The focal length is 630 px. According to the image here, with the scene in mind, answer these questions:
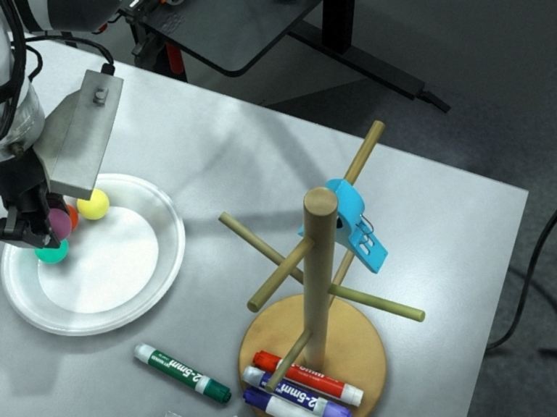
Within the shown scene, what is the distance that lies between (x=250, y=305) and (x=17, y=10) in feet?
1.076

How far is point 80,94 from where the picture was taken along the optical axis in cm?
59.6

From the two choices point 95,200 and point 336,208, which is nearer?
point 336,208

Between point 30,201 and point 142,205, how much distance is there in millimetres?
200

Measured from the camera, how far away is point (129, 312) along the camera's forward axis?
0.728 metres

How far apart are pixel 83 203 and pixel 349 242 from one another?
0.426 metres

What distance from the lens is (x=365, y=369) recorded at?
698 millimetres

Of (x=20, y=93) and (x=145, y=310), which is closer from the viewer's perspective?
(x=20, y=93)

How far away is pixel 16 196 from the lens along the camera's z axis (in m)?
0.611

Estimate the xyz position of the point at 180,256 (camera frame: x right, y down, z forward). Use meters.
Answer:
(-0.118, 0.058, 0.762)

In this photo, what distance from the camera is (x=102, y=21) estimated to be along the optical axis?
0.554m

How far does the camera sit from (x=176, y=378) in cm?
70.1

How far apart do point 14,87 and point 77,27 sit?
77 mm

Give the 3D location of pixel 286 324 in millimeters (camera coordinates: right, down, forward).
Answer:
(9, 134, 728)

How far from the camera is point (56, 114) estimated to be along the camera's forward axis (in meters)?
0.588

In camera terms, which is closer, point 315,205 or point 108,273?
point 315,205

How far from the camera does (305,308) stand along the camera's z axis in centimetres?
56.2

